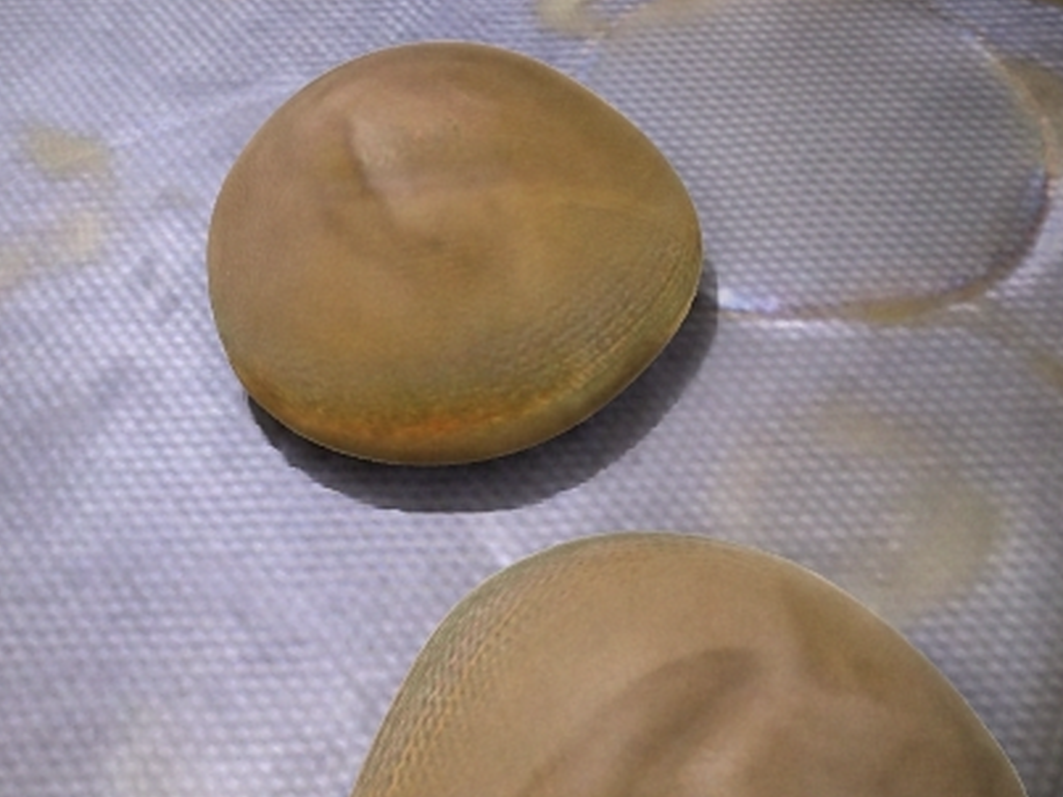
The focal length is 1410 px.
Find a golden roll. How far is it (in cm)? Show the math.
Location: (428, 244)
Opposite edges: (279, 420), (602, 97)
Size in the image = √((602 - 279)² + (420 - 97)²) = 457 px
Actual size ≈ 10.3 cm
Distance = focal length · actual size / size in the image = 1410 · 10.3 / 457 = 31.8 cm
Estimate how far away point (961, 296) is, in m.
0.33
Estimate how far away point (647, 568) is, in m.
0.25
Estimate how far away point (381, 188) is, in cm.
29.8
